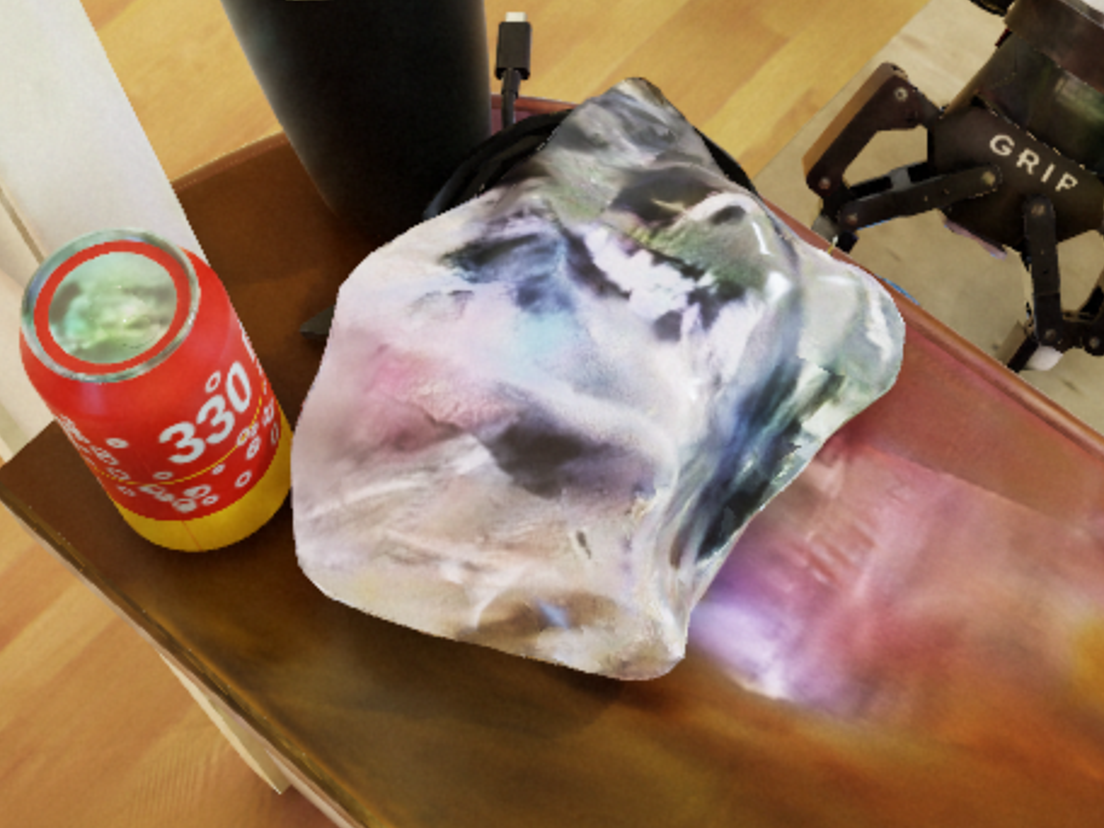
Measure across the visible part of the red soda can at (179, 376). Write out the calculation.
True span ≈ 6.2 cm
Endpoints: (65, 434), (249, 342)
Apparent span = √((249 − 65)² + (434 − 342)²) = 206 px
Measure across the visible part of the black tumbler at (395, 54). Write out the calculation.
True span ≈ 7.7 cm
Endpoints: (261, 87), (486, 32)
Apparent span = √((486 − 261)² + (87 − 32)²) = 232 px
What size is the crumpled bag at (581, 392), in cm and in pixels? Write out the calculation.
True span ≈ 19.4 cm
Endpoints: (436, 636), (726, 152)
Apparent span = √((726 − 436)² + (636 − 152)²) = 564 px
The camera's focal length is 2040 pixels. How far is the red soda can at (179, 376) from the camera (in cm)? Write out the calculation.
Distance = focal length × true span ÷ apparent span = 2040 × 6.2 ÷ 206 = 61.4 cm
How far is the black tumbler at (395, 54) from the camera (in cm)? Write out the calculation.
Distance = focal length × true span ÷ apparent span = 2040 × 7.7 ÷ 232 = 67.7 cm
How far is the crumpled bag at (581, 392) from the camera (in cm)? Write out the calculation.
Distance = focal length × true span ÷ apparent span = 2040 × 19.4 ÷ 564 = 70.2 cm
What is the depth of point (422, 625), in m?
0.66
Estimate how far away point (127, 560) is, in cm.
70.9
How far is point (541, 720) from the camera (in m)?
0.68
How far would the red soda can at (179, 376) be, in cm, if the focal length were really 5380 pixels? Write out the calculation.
Distance = focal length × true span ÷ apparent span = 5380 × 6.2 ÷ 206 = 161.9 cm
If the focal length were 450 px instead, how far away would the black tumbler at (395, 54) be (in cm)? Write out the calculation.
Distance = focal length × true span ÷ apparent span = 450 × 7.7 ÷ 232 = 14.9 cm
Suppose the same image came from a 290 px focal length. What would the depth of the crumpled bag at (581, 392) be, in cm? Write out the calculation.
Distance = focal length × true span ÷ apparent span = 290 × 19.4 ÷ 564 = 10.0 cm
